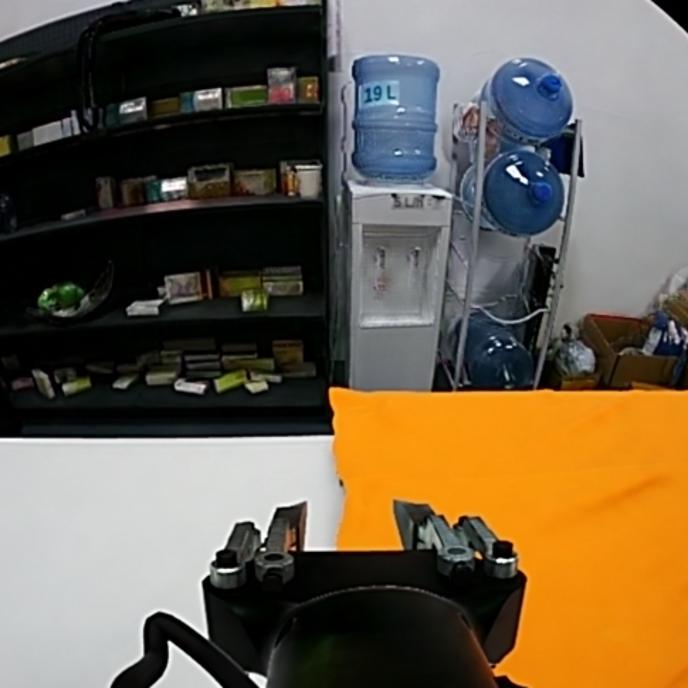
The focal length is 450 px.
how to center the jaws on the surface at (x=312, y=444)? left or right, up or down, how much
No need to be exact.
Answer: You'd go 3 centimetres left and 0 centimetres up.
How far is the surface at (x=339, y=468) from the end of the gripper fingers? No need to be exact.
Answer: About 13 centimetres from the surface at (x=339, y=468).
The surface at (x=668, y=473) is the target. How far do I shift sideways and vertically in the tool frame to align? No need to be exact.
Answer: It's 31 centimetres right and 2 centimetres down.
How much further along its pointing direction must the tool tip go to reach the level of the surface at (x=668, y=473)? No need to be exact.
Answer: Approximately 10 centimetres.
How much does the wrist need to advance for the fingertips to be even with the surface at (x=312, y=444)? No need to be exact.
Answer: Estimated 17 centimetres.
